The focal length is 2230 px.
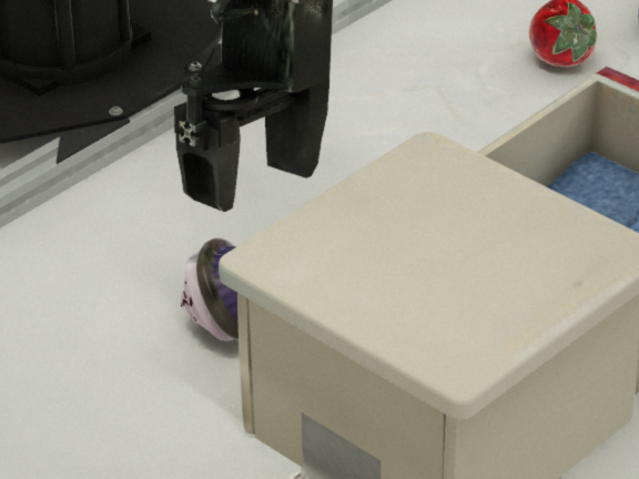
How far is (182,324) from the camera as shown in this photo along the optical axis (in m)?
1.146

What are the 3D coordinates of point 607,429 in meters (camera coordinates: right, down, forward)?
(0.137, 0.090, 1.061)

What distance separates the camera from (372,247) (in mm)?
1019

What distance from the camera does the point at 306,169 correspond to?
1.104 m

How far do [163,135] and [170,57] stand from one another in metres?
0.052

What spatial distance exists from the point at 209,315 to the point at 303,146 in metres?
0.097

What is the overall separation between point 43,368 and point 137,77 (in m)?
0.238

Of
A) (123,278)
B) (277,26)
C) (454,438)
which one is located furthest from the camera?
(123,278)

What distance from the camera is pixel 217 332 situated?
3.661 ft

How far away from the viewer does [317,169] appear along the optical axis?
4.128 feet

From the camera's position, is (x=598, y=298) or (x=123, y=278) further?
(x=123, y=278)

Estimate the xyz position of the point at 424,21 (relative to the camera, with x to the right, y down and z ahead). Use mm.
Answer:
(65, -135, 1387)

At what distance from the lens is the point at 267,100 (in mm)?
1075

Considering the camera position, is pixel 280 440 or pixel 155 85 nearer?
pixel 280 440

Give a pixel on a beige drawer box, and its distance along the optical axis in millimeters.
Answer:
(357, 330), 970 millimeters

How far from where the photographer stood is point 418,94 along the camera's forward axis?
1.319m

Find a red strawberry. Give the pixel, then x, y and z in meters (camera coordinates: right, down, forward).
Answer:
(570, 41), at (0.148, -0.116, 1.316)

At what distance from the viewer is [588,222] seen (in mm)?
1032

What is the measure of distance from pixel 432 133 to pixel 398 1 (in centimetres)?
32.8
